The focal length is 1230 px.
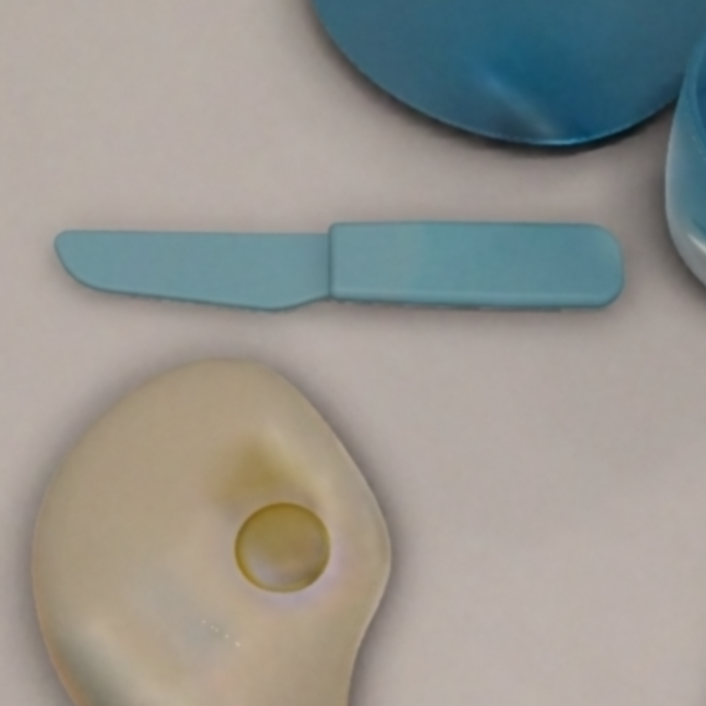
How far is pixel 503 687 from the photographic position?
21.9 centimetres

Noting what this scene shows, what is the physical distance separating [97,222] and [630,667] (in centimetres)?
14.0

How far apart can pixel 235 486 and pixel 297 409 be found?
0.062 feet

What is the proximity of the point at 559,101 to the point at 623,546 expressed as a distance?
0.10m

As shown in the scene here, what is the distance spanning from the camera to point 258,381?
23.4cm

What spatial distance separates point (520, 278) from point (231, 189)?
6.5 cm

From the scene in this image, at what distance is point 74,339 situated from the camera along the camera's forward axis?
0.822 feet

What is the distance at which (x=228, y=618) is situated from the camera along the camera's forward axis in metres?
0.21

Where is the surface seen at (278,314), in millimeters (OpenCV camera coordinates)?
(-15, -8, 253)

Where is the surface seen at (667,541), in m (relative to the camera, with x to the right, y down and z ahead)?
(0.061, 0.036, 0.231)

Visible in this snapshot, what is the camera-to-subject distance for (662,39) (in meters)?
0.28

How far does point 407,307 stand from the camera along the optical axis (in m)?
0.25

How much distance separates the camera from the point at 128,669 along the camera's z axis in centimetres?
21.0

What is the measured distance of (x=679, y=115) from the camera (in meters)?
0.23

